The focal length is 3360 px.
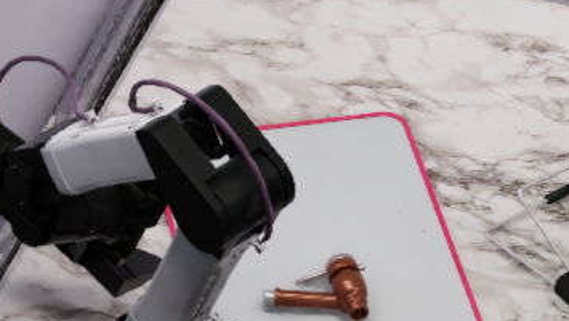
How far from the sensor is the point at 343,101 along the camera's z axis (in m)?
3.601

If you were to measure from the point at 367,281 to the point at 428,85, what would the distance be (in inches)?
12.64

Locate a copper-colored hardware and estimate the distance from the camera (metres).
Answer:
[343,275], 3.344 metres

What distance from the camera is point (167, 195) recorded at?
2920 mm

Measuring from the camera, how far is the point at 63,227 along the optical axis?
3142mm

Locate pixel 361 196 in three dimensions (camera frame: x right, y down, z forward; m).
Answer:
(0.080, 0.037, 3.483)

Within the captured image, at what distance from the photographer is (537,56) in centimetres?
367.1

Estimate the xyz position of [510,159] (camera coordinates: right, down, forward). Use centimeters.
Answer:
(23.7, -0.1, 354.2)

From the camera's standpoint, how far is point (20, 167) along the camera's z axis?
121.26 inches

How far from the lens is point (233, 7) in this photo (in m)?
3.714

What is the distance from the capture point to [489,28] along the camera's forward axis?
12.154 feet

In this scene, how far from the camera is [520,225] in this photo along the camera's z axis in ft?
11.372
